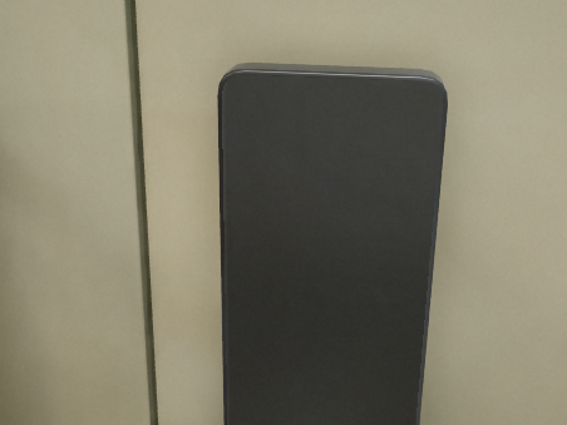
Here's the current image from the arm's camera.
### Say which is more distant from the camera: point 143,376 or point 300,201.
Point 143,376.

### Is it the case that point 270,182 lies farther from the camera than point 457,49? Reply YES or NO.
NO.

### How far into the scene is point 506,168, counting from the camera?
143 millimeters.

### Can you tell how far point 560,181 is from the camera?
143 millimeters.

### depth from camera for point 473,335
156 millimeters.

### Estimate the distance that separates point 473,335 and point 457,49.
55 millimeters.

